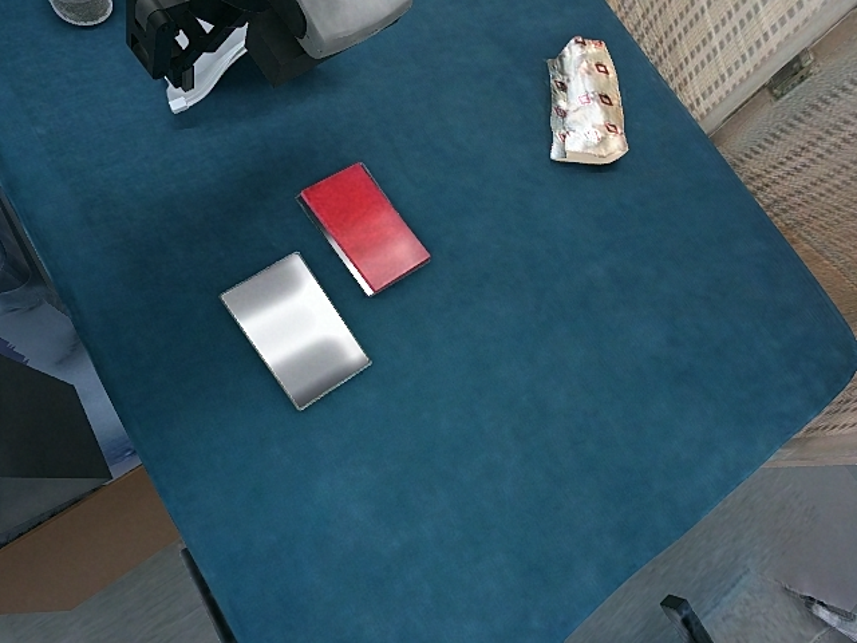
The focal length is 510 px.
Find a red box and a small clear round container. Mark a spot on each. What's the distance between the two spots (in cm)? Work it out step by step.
Red box: at (379, 245), depth ≈ 48.3 cm
Small clear round container: at (87, 18), depth ≈ 48.2 cm
Offset across the image ≈ 34.9 cm
Depth offset = 48.3 - 48.2 = 0.1 cm
Distance = √(offset across the image² + depth offset²) = √(34.9² + 0.1²) = 34.9 cm
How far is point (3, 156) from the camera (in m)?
0.437
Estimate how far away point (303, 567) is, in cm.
39.9
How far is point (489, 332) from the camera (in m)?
0.494
